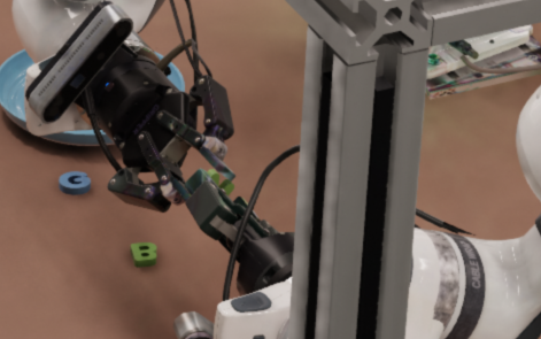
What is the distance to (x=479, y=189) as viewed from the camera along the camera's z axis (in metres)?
3.543

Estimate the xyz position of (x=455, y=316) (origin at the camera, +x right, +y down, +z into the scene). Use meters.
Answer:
(0.146, 0.116, 2.769)

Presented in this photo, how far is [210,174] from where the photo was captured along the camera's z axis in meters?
3.025

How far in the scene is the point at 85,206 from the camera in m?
3.490

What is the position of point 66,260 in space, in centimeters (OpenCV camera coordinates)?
(-19.8, 8.8, 340.5)

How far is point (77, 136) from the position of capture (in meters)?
3.555

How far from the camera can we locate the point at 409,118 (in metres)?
1.516

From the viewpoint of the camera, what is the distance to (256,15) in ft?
12.574

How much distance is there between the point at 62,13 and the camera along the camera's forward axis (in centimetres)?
321.5

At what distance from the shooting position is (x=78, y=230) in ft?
11.325

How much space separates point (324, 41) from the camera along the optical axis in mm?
1507

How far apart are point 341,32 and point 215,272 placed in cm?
191.7

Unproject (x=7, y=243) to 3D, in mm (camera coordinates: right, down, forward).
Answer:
(-256, 72, 3428)

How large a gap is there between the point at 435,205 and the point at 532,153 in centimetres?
90.0
